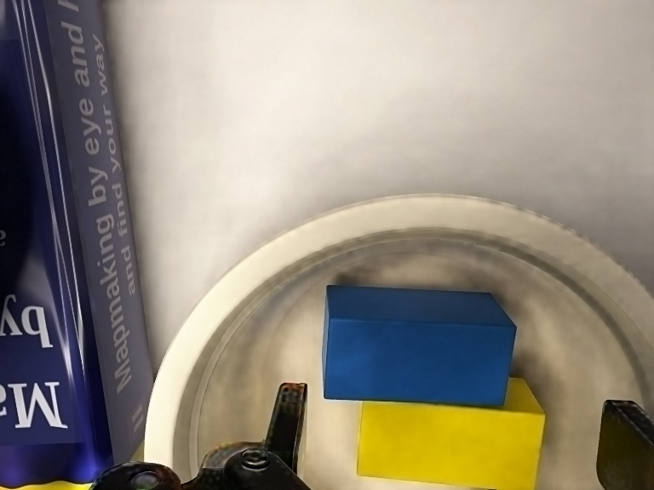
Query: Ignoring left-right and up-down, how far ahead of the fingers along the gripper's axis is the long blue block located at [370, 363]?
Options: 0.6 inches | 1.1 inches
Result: 1.1 inches
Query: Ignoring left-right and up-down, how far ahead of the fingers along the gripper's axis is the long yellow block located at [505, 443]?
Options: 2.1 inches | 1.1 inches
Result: 1.1 inches
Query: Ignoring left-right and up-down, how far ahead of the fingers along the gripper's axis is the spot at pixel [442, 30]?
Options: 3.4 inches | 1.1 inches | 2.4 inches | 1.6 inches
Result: 2.4 inches
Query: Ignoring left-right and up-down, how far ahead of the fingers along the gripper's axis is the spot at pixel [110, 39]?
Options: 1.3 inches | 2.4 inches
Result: 2.4 inches
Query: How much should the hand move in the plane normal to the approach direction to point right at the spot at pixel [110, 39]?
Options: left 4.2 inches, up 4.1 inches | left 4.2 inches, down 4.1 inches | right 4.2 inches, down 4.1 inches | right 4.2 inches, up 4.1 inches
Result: left 4.2 inches, up 4.1 inches
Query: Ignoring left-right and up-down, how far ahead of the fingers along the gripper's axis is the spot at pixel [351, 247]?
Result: 0.4 inches.
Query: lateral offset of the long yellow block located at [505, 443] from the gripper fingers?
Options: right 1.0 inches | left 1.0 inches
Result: right 1.0 inches
